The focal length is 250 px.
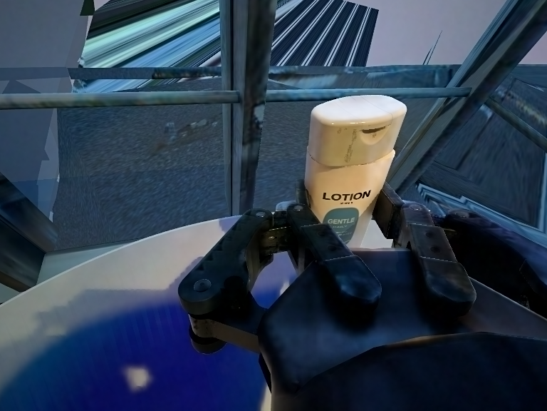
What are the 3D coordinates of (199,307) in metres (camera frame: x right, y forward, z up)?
(-0.022, 0.076, -0.031)

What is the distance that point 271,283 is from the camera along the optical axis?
0.891 ft

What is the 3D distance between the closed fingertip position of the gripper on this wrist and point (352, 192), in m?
0.031

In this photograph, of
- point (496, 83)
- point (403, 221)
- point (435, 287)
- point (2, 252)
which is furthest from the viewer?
point (2, 252)

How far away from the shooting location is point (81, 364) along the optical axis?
0.681ft

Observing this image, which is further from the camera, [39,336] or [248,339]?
[39,336]

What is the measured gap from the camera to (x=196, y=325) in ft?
0.265

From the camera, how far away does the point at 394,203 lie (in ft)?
0.428

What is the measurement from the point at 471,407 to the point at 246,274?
63mm

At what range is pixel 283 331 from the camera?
0.222 feet

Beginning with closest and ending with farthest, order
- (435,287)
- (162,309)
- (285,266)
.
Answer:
(435,287) → (162,309) → (285,266)

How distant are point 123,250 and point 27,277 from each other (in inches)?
51.41

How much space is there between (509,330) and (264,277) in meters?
0.225

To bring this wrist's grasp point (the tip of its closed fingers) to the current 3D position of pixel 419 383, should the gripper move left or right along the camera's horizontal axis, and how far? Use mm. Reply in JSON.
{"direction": "left", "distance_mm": 22}

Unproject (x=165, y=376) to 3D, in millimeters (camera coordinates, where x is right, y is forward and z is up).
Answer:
(-91, 211, -144)

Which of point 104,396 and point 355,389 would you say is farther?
point 104,396

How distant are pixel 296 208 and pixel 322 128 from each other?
39 millimetres

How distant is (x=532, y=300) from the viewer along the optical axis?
82mm

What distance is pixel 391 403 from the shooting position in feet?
0.114

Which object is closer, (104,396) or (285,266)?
(104,396)

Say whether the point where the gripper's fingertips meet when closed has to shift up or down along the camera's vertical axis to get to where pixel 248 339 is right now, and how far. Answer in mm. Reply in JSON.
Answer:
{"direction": "down", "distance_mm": 50}

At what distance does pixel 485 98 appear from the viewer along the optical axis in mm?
913

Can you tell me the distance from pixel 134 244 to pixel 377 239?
29.4cm

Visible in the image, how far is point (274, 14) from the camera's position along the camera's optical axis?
1.749 ft

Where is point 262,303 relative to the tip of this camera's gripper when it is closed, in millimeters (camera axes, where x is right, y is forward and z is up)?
(-54, 89, -110)

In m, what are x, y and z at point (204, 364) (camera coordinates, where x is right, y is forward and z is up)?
(-0.060, 0.220, -0.139)

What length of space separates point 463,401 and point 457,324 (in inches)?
1.80
